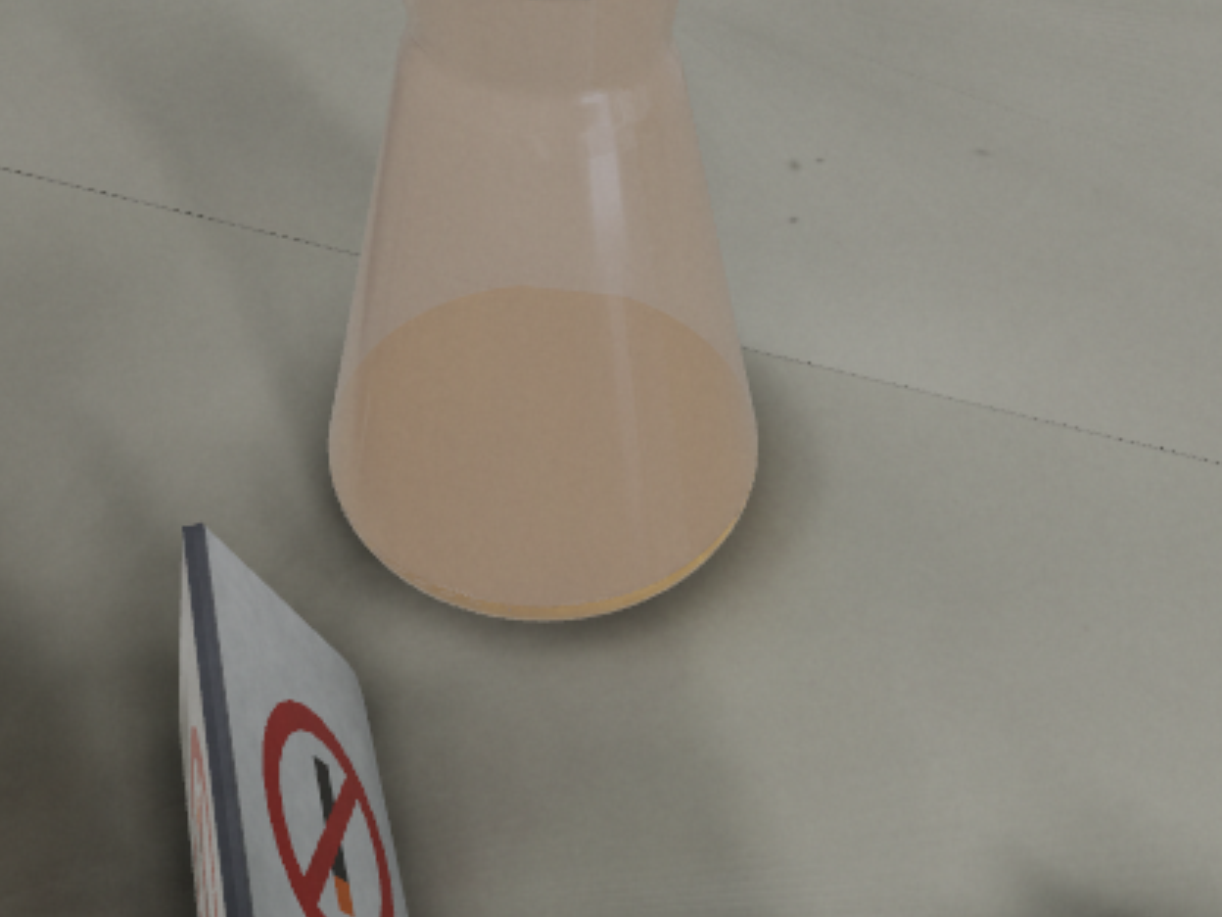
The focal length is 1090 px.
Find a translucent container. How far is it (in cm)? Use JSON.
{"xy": [515, 121], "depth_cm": 17.3}
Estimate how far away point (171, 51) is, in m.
0.368
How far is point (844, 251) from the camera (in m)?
0.342
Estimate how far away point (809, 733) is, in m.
0.239
